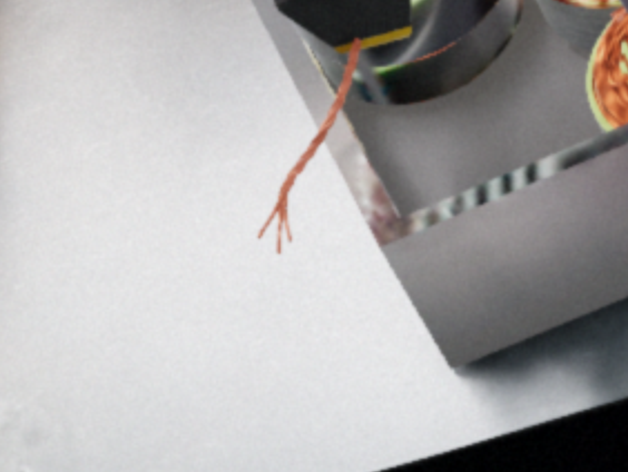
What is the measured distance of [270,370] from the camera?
4.335 ft

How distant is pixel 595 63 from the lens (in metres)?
1.268

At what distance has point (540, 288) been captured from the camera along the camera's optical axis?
125.0 cm

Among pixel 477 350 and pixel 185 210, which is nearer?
pixel 477 350

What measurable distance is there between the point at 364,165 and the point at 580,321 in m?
0.129

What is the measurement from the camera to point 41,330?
4.572 feet

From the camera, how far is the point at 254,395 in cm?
131.6

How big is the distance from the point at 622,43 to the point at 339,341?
201mm

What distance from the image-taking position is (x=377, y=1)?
1.132 m

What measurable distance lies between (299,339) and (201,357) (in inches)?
2.06

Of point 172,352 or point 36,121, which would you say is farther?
point 36,121

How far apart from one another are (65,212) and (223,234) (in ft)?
0.330

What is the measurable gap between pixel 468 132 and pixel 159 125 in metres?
0.191

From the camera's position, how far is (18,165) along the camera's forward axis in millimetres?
1473

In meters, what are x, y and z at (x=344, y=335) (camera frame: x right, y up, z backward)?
(0.015, -0.048, -1.318)

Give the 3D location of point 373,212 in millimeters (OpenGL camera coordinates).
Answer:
(27, 11, -1221)

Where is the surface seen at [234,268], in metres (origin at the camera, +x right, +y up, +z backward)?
(-0.040, -0.016, -1.370)

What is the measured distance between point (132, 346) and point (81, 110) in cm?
17.5

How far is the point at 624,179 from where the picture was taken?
1.207 metres

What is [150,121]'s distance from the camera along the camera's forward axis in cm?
145.6
